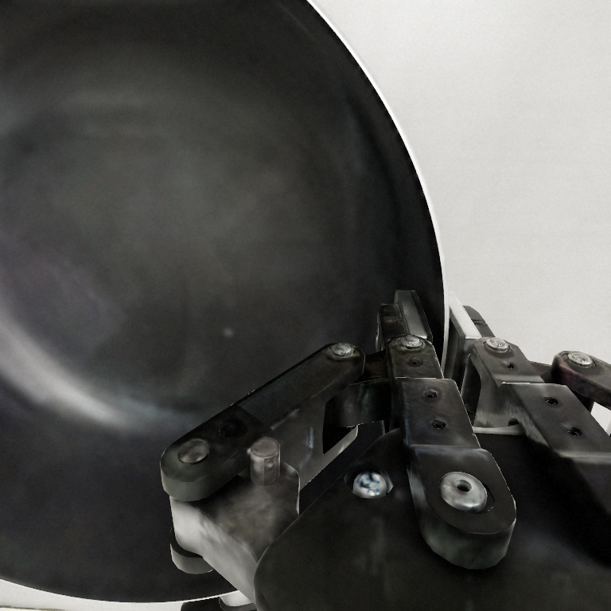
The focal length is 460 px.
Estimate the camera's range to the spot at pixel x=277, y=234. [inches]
Estimated at 9.0 inches.

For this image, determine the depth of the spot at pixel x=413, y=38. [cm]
Depth: 19.9 centimeters.

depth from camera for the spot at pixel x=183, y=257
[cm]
Estimated at 23.7 centimeters.

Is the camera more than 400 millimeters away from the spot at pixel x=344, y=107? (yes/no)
No

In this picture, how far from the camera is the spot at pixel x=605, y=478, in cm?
7.0 centimeters, roughly.

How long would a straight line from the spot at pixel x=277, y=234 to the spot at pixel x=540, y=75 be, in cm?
It's about 13.8 centimeters.

